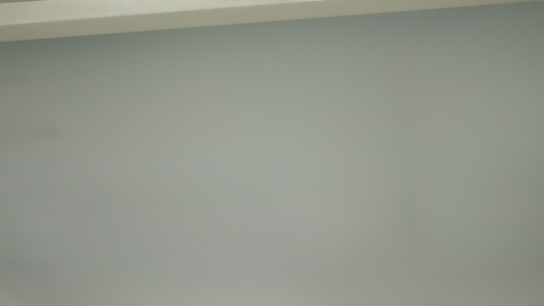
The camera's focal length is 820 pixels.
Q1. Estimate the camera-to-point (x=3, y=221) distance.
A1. 18.6 inches

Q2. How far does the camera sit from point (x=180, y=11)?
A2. 12.7 inches

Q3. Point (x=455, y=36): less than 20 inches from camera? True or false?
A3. true

